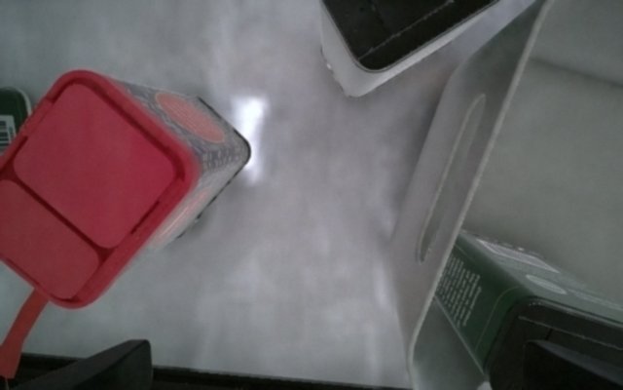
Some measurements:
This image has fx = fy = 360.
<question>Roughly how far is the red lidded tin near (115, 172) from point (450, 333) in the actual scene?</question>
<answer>About 14.5 cm</answer>
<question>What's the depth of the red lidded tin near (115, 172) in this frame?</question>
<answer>About 10.2 cm</answer>
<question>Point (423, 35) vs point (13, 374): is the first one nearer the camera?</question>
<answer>Yes</answer>
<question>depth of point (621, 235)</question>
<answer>About 17.6 cm</answer>
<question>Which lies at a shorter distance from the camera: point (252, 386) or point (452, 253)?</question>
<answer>Point (452, 253)</answer>
